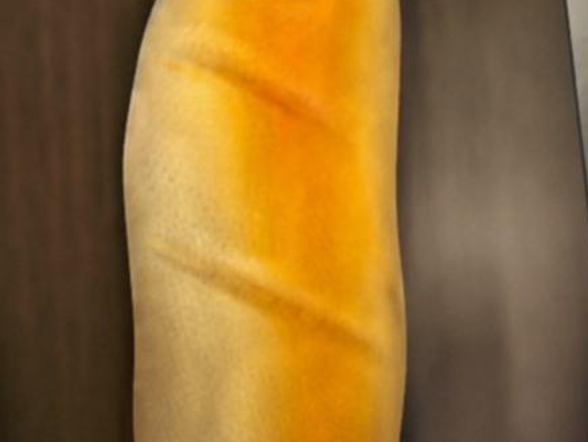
How far back from the lens is the spot at pixel <67, 101>? Reply in plain English.
Answer: The camera is 3.7 in from the spot at pixel <67, 101>.
How far back from the lens is the yellow toy bread at <259, 148>? Reply in plain English.
Answer: The camera is 2.9 in from the yellow toy bread at <259, 148>.
How far back from the lens is the spot at pixel <425, 49>? Reply in plain English.
Answer: The camera is 3.8 in from the spot at pixel <425, 49>.
How far back from the lens is the spot at pixel <415, 2>? Reply in plain English.
Answer: The camera is 3.8 in from the spot at pixel <415, 2>.
